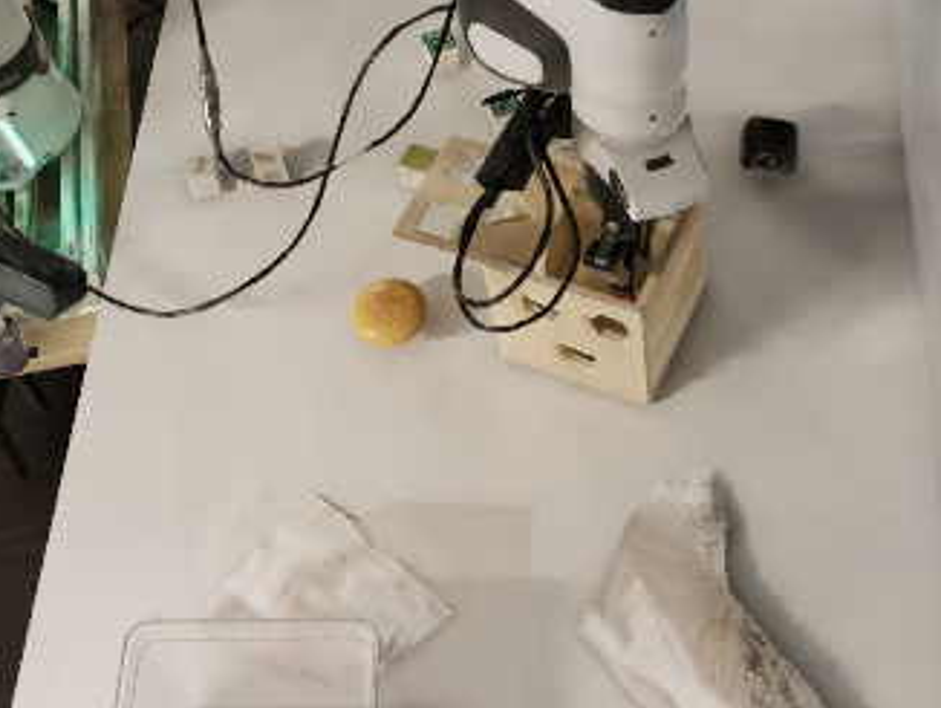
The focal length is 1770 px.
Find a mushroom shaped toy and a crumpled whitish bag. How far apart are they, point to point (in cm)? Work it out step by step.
Mushroom shaped toy: pixel (399, 299), depth ~ 160.3 cm
Crumpled whitish bag: pixel (734, 694), depth ~ 135.8 cm
Gap across the image ~ 38.4 cm
Depth gap = 160.3 - 135.8 = 24.5 cm
Total distance = sqrt(gap across the image**2 + depth gap**2) = sqrt(38.4**2 + 24.5**2) = 45.6 cm
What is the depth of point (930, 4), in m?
1.445
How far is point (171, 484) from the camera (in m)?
1.588
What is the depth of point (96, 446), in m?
1.627
